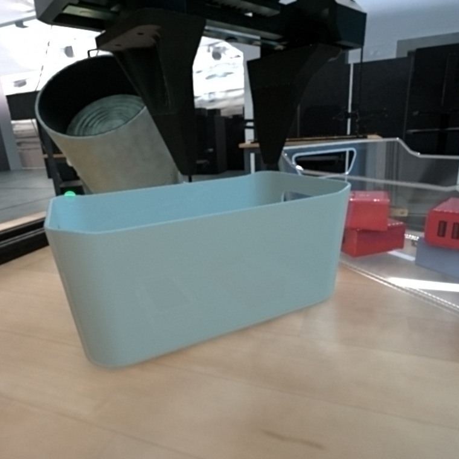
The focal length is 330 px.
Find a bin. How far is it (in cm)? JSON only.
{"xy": [157, 293], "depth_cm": 18.1}
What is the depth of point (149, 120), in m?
0.289
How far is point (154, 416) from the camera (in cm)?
15.8
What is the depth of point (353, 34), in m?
0.205
